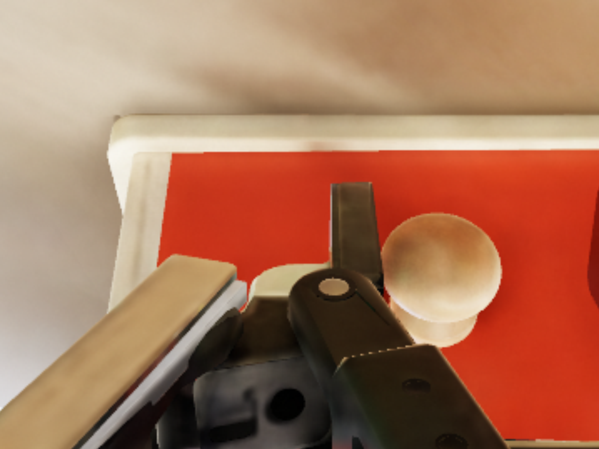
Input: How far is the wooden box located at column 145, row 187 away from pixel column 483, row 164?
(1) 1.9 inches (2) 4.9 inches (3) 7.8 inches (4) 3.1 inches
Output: (4) 3.1 inches
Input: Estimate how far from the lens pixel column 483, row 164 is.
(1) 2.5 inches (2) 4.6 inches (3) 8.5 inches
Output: (3) 8.5 inches
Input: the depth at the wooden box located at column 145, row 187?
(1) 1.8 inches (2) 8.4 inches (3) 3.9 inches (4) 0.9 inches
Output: (2) 8.4 inches
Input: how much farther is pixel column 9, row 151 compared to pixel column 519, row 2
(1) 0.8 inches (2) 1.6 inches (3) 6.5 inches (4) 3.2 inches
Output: (2) 1.6 inches
